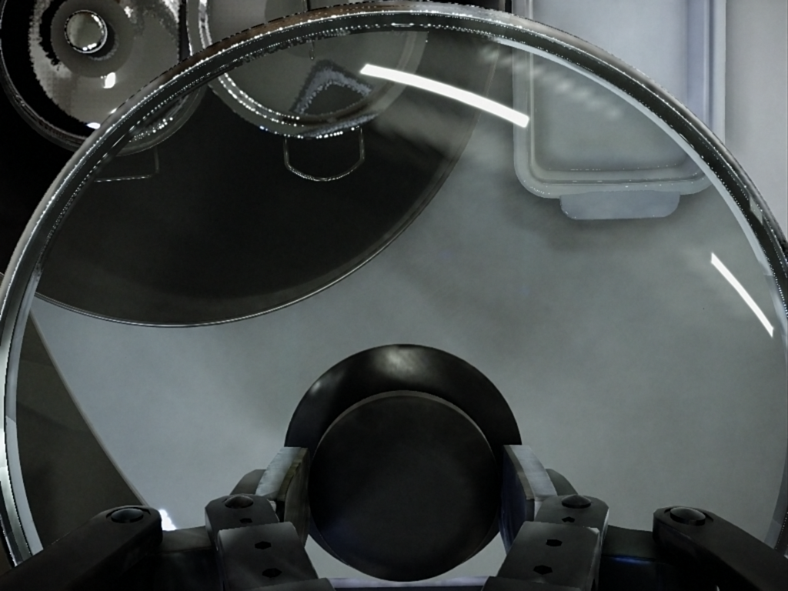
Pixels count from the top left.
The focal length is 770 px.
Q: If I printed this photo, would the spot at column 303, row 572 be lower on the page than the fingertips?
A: yes
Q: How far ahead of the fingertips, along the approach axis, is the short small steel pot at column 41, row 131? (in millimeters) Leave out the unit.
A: 167
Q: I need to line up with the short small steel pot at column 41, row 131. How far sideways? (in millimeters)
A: 162 left
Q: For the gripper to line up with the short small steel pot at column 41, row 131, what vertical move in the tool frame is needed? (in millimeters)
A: 105 up
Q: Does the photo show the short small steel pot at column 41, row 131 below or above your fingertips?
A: above
